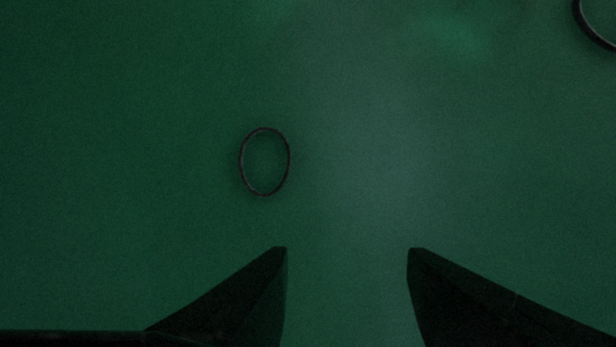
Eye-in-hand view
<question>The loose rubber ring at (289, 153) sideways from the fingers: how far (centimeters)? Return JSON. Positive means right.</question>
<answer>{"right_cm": -2.0}</answer>
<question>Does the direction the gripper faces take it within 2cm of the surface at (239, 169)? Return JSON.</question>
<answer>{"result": false}</answer>
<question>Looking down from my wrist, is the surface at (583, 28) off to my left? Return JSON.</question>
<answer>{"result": false}</answer>
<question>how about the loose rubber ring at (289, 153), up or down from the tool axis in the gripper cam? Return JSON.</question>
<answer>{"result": "up"}</answer>
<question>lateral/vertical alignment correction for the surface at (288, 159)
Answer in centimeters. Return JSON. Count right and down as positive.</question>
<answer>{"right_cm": -2.1, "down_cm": -1.8}</answer>
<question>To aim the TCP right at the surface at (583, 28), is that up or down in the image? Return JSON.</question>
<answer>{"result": "up"}</answer>
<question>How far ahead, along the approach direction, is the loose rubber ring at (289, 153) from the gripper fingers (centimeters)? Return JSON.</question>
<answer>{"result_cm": 5.6}</answer>
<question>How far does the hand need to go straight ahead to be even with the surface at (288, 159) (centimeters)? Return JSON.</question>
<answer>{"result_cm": 5.6}</answer>
